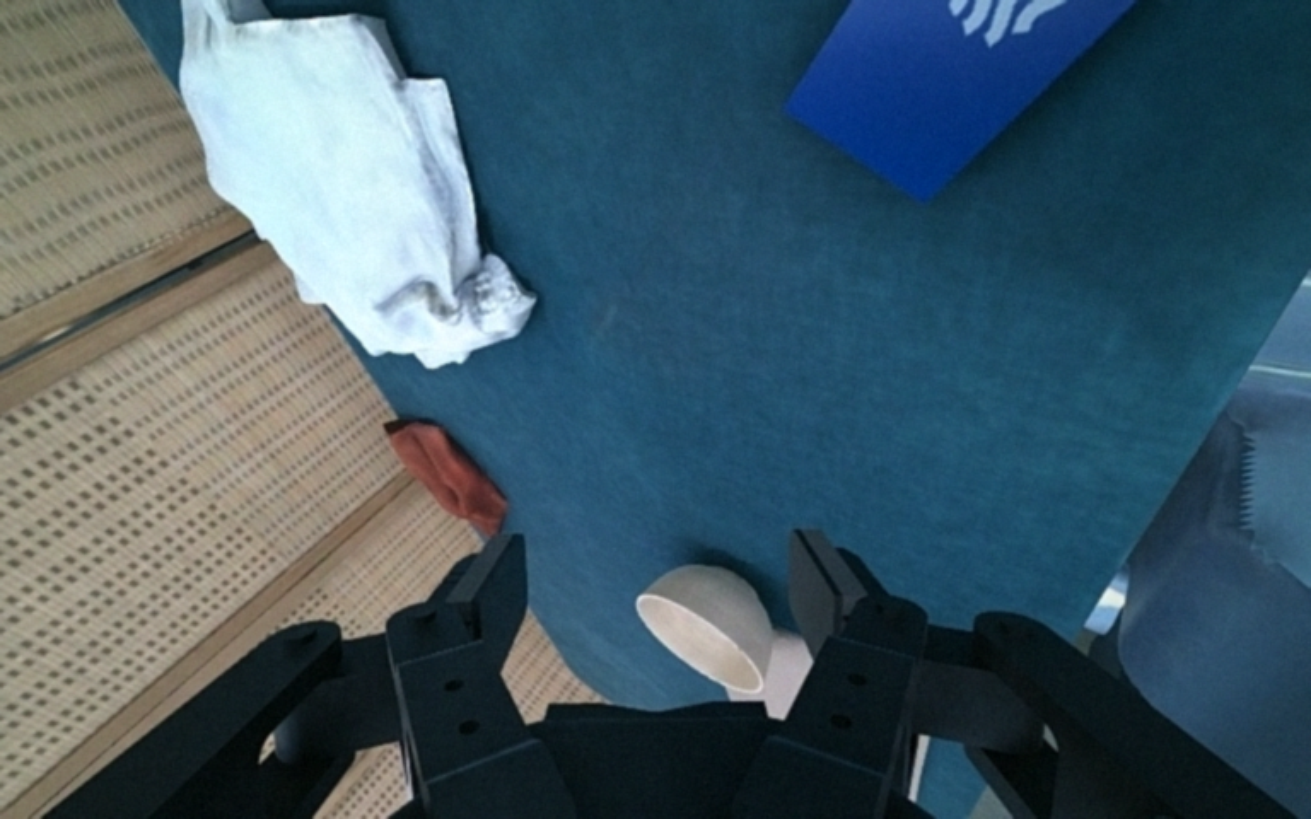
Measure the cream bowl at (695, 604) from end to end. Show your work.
Actual span: about 10.4 cm
Edges: (665, 573), (766, 673)
Apparent span = sqrt((766 - 665)^2 + (673 - 573)^2) = 142 px
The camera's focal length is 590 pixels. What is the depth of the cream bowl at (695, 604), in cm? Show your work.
Depth = focal length * actual span / apparent span = 590 * 10.4 / 142 = 43.2 cm
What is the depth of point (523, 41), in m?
0.255
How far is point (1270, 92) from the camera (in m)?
0.141
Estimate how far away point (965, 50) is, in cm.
15.3
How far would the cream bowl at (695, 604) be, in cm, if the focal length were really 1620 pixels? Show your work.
Depth = focal length * actual span / apparent span = 1620 * 10.4 / 142 = 118.6 cm
